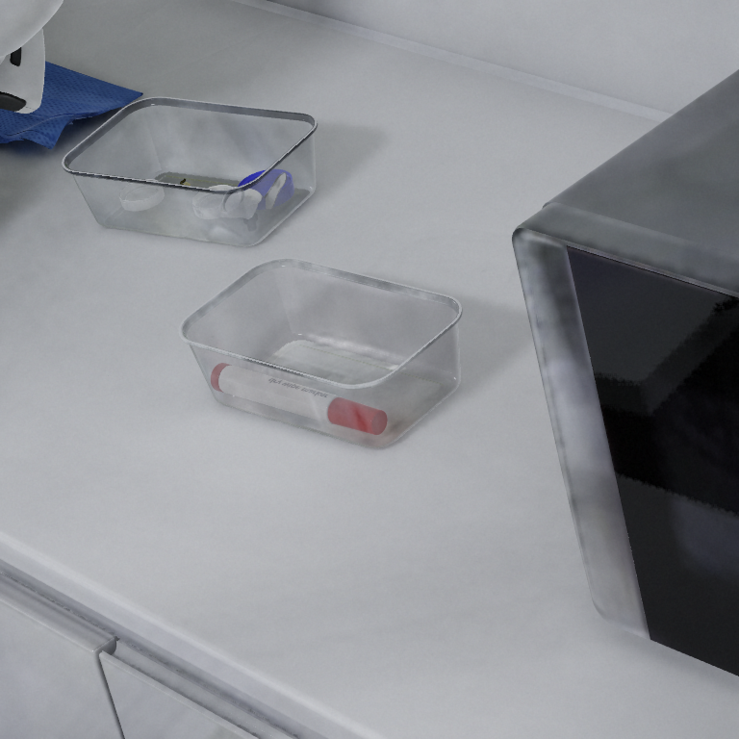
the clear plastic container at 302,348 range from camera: 1.83 metres
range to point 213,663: 1.59 metres
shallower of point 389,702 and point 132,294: Point 389,702
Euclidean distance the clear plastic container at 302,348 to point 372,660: 0.34 metres
